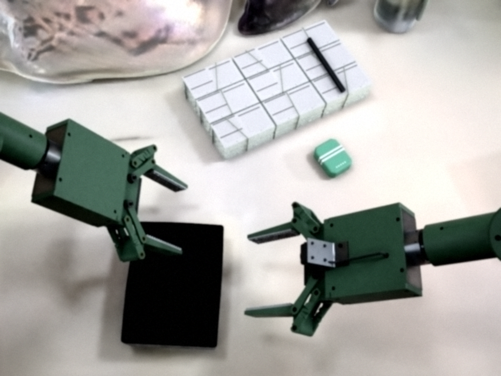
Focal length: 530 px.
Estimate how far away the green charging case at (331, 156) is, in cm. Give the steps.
True size ~ 5.5 cm
Edges: (322, 143), (342, 172)
Size in pixels = sqrt((342 - 322)**2 + (172 - 143)**2) = 35 px
Distance = focal length * true size / size in pixels = 530 * 5.5 / 35 = 83.3 cm
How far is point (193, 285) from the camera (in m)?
0.75
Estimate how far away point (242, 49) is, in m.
0.92
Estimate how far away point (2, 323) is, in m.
0.72
